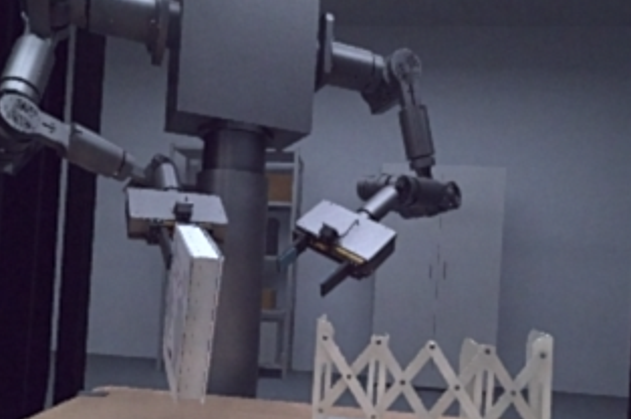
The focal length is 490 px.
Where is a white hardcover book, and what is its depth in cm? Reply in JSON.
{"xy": [198, 276], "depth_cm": 60.3}
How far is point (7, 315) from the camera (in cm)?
204.6
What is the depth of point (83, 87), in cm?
182.7
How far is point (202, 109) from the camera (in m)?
0.944
